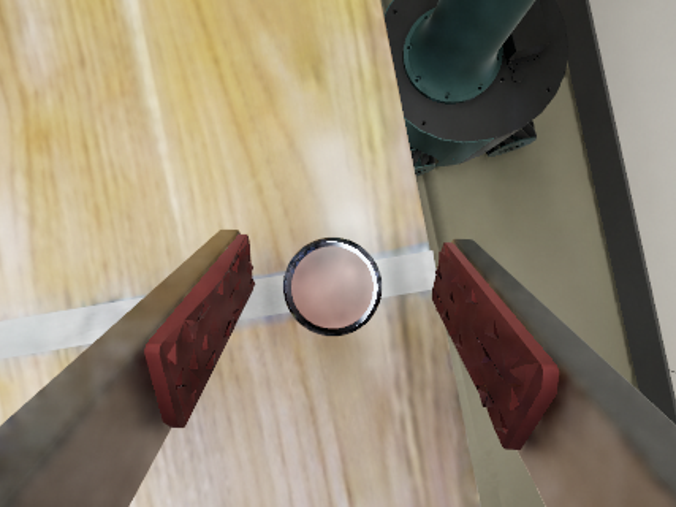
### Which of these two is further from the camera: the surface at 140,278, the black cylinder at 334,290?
The surface at 140,278

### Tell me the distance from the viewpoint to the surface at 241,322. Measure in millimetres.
Approximately 131 millimetres

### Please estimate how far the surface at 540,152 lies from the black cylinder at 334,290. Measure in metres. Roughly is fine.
Approximately 1.25 metres

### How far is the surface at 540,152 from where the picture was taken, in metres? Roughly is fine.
Approximately 1.04 metres

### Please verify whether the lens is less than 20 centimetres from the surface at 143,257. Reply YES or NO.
YES

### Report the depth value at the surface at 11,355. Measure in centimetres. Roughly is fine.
Approximately 13 centimetres

